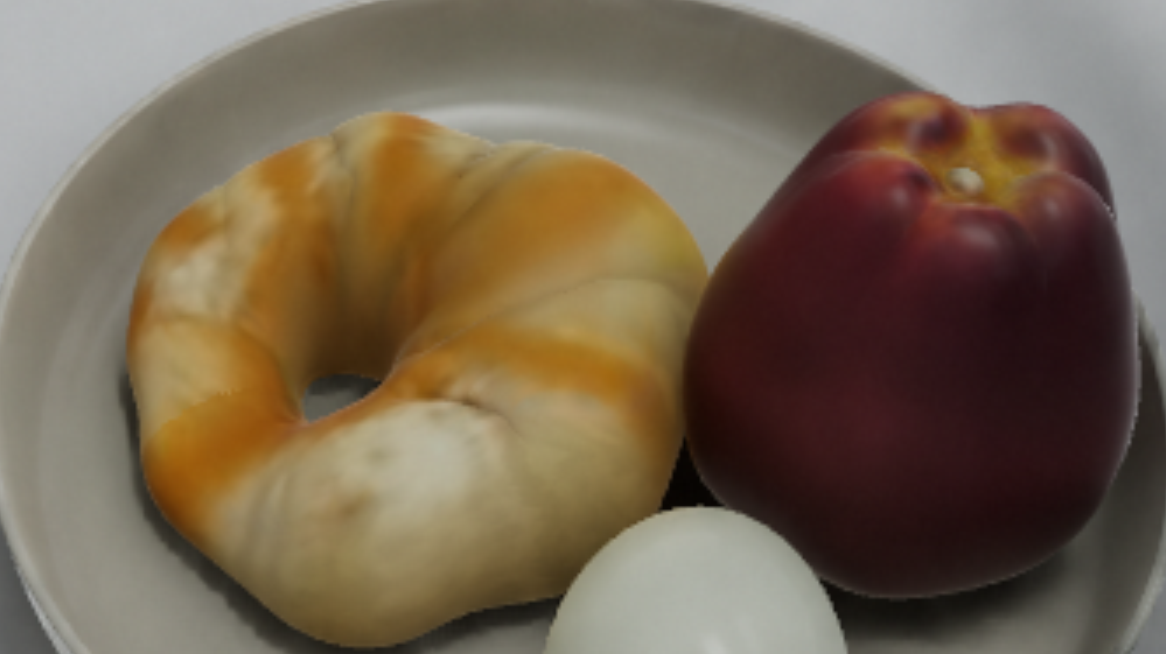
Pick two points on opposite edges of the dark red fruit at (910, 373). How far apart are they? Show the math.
Actual size: about 8.5 cm
Edges: (910, 90), (910, 598)
Size in the image = 598 - 90 = 508 px
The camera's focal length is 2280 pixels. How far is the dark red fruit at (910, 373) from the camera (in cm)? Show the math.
Distance from the camera = focal length * actual size / size in the image = 2280 * 8.5 / 508 = 38.1 cm
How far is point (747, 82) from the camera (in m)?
0.47
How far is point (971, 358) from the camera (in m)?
0.35
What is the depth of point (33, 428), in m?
0.42
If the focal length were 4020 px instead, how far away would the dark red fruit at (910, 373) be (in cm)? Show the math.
Distance from the camera = focal length * actual size / size in the image = 4020 * 8.5 / 508 = 67.3 cm
